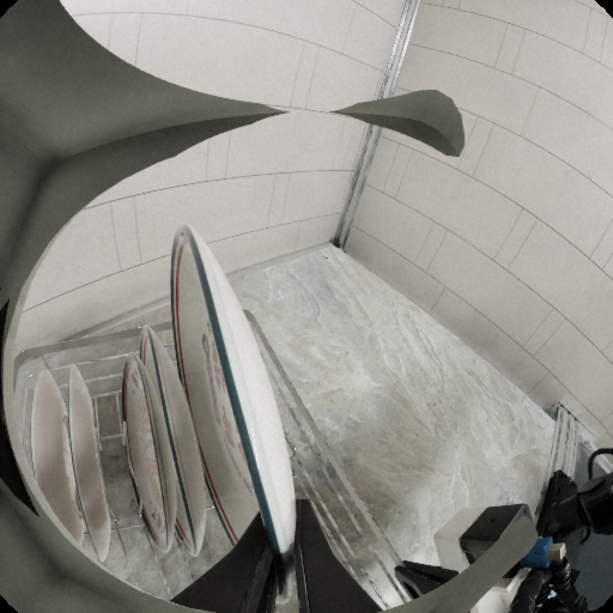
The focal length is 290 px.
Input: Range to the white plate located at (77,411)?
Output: Roughly 14.5 cm from the viewpoint.
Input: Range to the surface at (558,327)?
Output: Roughly 45.5 cm from the viewpoint.
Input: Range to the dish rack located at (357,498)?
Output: Roughly 20.6 cm from the viewpoint.
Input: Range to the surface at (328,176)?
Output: Roughly 61.2 cm from the viewpoint.
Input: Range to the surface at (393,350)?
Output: Roughly 50.4 cm from the viewpoint.
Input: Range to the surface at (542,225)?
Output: Roughly 42.2 cm from the viewpoint.
